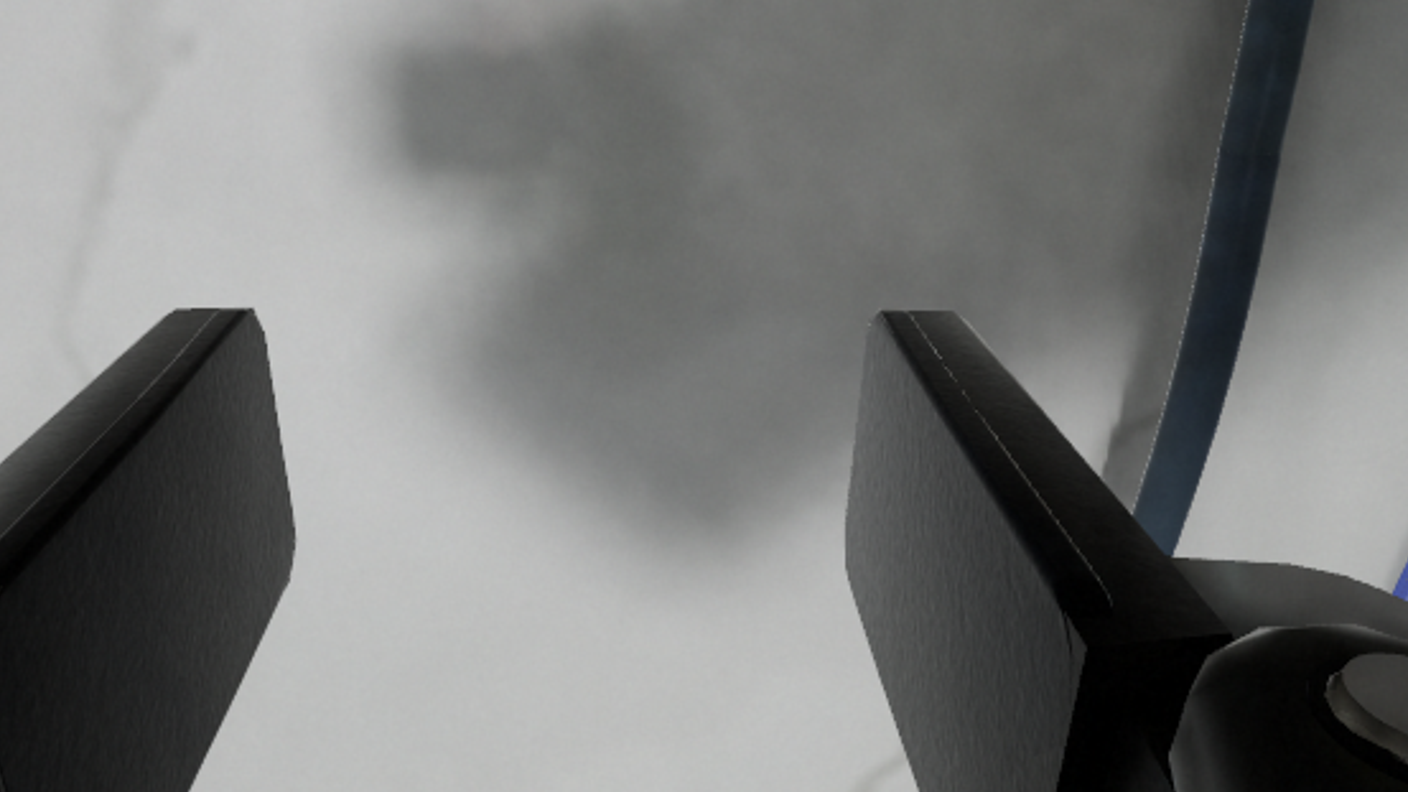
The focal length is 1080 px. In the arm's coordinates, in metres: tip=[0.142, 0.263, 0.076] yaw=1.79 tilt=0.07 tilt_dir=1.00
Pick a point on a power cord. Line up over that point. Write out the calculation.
Power cord: at (1215, 278)
Going straight down, the gripper lands at: (560, 82)
Error right in the image ≈ 0.104 m
Error up in the image ≈ -0.026 m
Image right, in the arm's axes = (cos(yaw), sin(yaw)) = (cos(1.79), sin(1.79)) = (-0.217, 0.976)
Image up, in the arm's axes = (-sin(yaw), cos(yaw)) = (-0.976, -0.217)
Move = error right * image right + error up * image up = 0.104 * (-0.217, 0.976) + (-0.026) * (-0.976, -0.217) = (0.003, 0.107) m
Goal = tip + move = (0.142, 0.263) + (0.003, 0.107) = (0.145, 0.370) m
Length of the move = sqrt(0.003^2 + 0.107^2) = 0.107 m
Lined up before moving (within 0.02 m)? 0.107 >= 0.02, so no
